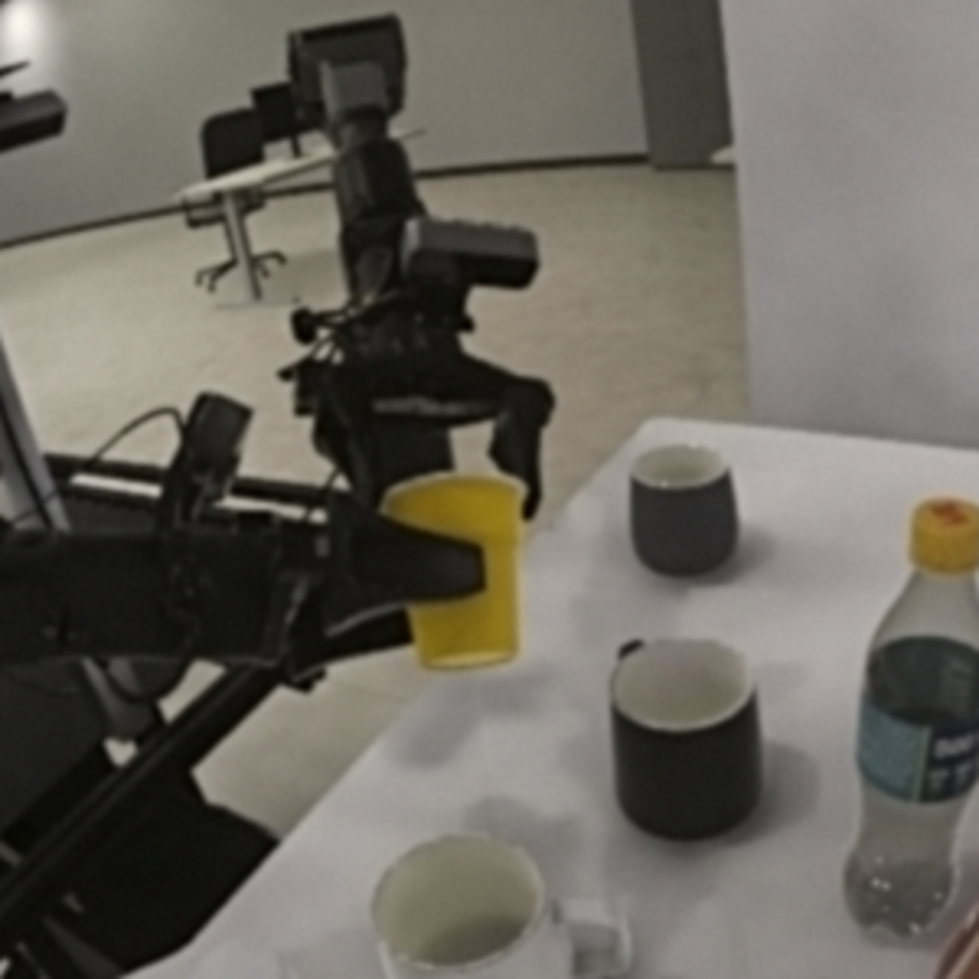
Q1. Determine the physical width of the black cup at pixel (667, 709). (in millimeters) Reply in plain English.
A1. 86mm, roughly.

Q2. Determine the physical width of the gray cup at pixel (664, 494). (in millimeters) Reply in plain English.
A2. 85mm, roughly.

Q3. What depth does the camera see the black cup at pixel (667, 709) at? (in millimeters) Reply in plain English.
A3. Its depth is about 576mm.

